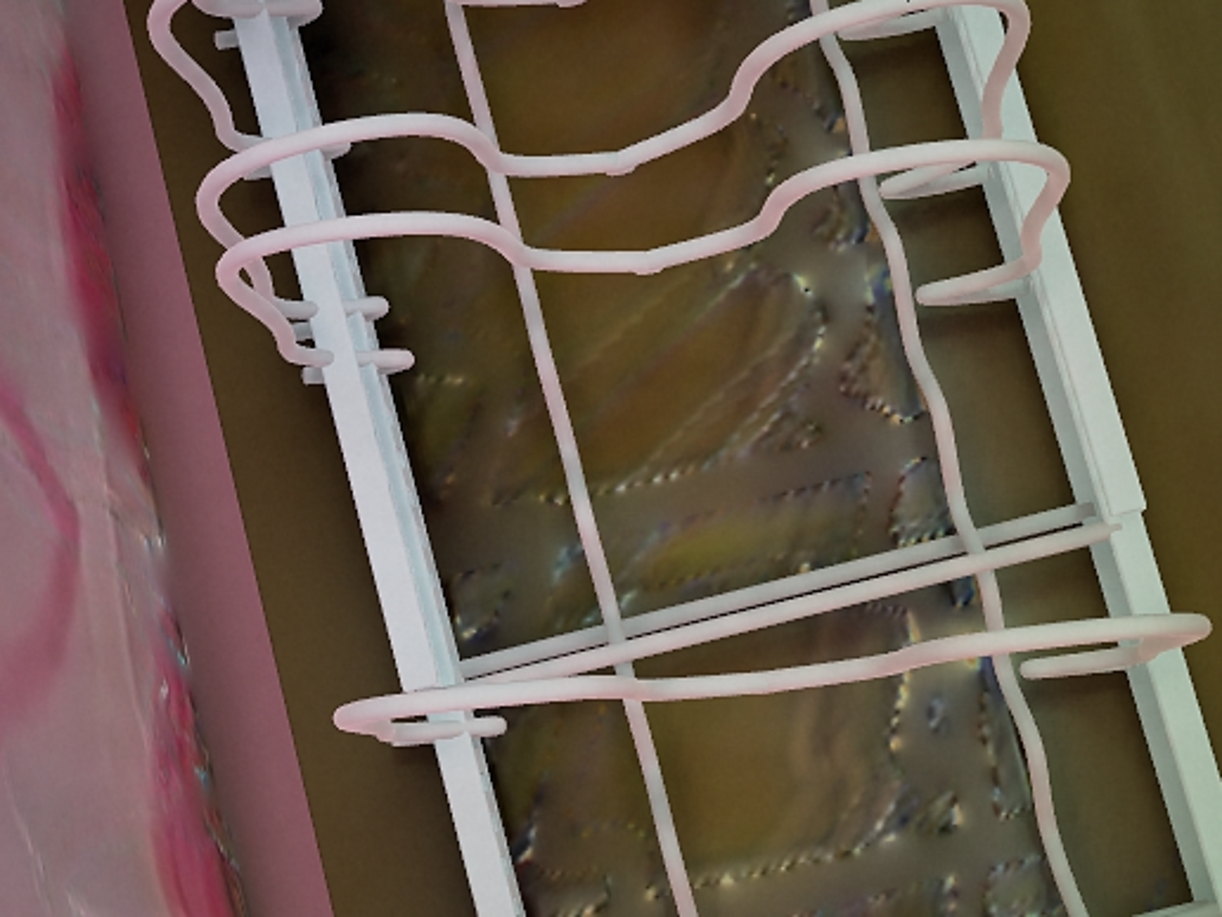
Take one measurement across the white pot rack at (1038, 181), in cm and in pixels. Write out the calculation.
Real size ~ 17.6 cm
Opposite edges: (365, 539), (1095, 342)
Size in pixels = sqrt((1095 - 365)**2 + (539 - 342)**2) = 756 px
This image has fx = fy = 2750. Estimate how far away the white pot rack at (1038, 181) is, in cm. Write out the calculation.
Distance = focal length * real size / size in pixels = 2750 * 17.6 / 756 = 64.0 cm
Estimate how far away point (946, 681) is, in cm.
66.7
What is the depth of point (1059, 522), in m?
0.665
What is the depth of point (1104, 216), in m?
0.680
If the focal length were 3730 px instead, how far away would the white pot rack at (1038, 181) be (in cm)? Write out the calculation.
Distance = focal length * real size / size in pixels = 3730 * 17.6 / 756 = 86.8 cm
